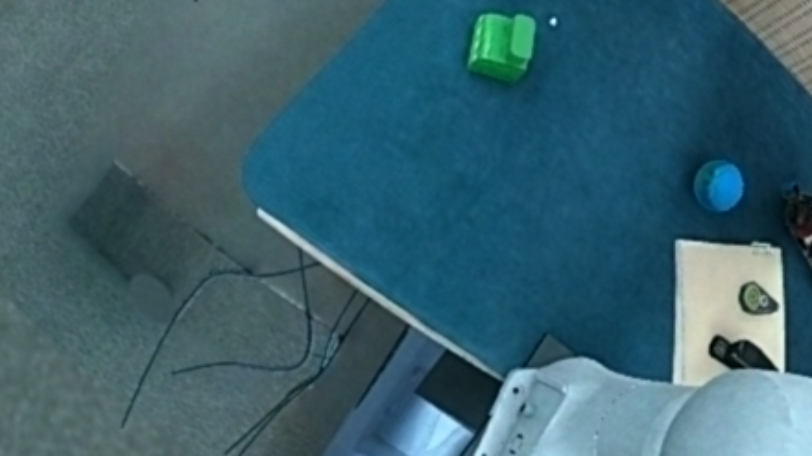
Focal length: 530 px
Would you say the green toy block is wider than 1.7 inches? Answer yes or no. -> Yes.
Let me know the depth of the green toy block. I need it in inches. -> 23.6 inches.
